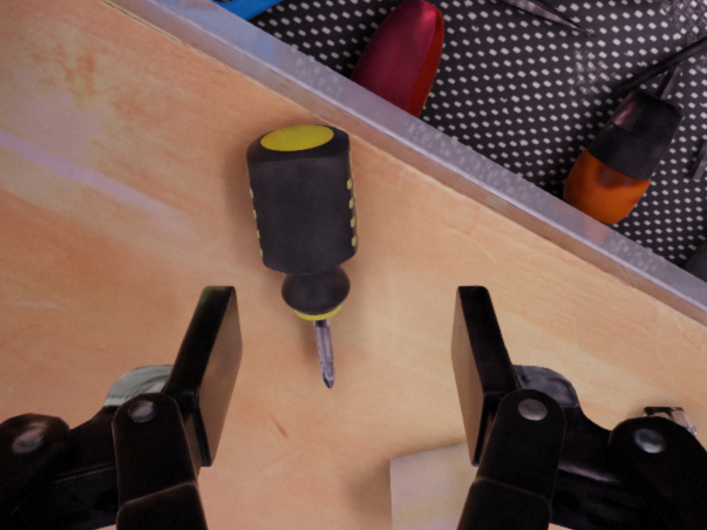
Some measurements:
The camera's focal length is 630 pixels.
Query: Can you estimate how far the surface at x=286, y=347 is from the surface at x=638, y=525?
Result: About 0.156 m apart.
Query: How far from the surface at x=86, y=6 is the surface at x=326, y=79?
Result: That's roughly 0.083 m.
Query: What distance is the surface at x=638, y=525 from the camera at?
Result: That's 0.110 m.
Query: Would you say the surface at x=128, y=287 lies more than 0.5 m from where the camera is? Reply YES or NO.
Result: NO.
